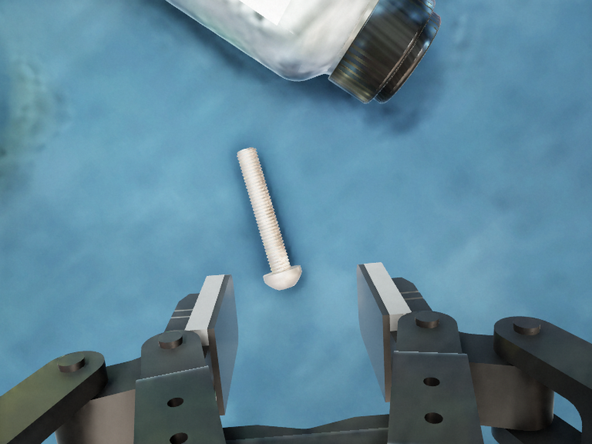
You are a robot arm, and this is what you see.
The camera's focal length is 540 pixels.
Which is further into the scene, the metal screw at <260, 203> or the spot at <408, 72>? Reply in plain English.
Answer:
Comparing the spot at <408, 72> and the metal screw at <260, 203>, the more distant object is the metal screw at <260, 203>.
Which is further into the scene, the spot at <236, 377> or the spot at <201, 330>? Reply in plain English.
Answer:
Comparing the spot at <201, 330> and the spot at <236, 377>, the more distant object is the spot at <236, 377>.
Which is further into the scene, the spot at <449, 381> or the spot at <378, 112>? Reply in plain English.
Answer:
Comparing the spot at <378, 112> and the spot at <449, 381>, the more distant object is the spot at <378, 112>.
i need the depth for the spot at <119, 214>
Roughly is fine. Reply in plain English.
Answer:
From the lens, the spot at <119, 214> is about 8 inches away.
From the camera, how far is the spot at <445, 37>? Roughly is fine. Reply in plain English.
Answer:
The z-distance from the camera to the spot at <445, 37> is 8 inches.
The metal screw at <260, 203> is how far from the spot at <408, 72>? Roughly is fine. Reply in plain English.
Answer:
The actual distance between the spot at <408, 72> and the metal screw at <260, 203> is close to 3 inches.
